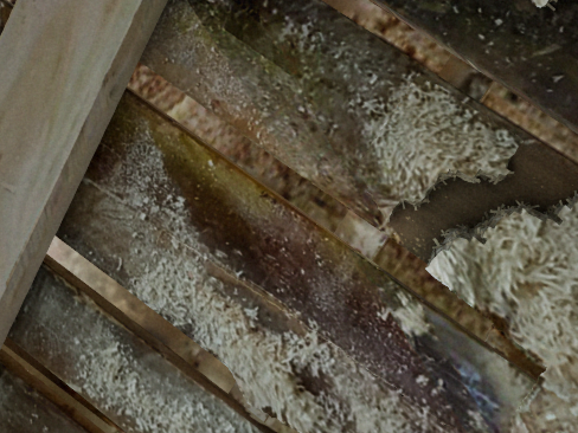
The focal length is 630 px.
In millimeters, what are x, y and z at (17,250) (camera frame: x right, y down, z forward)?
(-285, 36, 678)

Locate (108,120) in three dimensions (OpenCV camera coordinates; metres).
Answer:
(-0.195, -0.105, 0.698)

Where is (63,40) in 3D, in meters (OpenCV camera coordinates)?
(-0.231, -0.181, 0.664)

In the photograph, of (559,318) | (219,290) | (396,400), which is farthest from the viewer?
(219,290)

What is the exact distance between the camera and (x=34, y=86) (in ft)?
2.20

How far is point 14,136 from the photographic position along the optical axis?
0.68 meters

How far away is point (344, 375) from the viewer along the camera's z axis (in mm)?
644

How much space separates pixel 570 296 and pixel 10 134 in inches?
23.09

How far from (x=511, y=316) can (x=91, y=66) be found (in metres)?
0.49

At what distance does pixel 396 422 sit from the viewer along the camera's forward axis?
2.067 ft

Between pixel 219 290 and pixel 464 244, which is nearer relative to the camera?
pixel 464 244

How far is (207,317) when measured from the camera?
0.68m

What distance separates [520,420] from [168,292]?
15.07 inches

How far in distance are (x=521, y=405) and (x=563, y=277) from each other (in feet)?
0.44

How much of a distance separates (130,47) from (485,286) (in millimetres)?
434

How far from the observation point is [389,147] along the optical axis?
0.63 metres

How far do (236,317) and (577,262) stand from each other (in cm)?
34.3

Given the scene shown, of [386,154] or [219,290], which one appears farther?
[219,290]

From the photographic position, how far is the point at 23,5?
2.212 ft

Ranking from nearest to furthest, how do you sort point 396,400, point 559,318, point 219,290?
point 559,318 → point 396,400 → point 219,290

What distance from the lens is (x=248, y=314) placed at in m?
0.67

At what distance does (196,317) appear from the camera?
2.233 ft
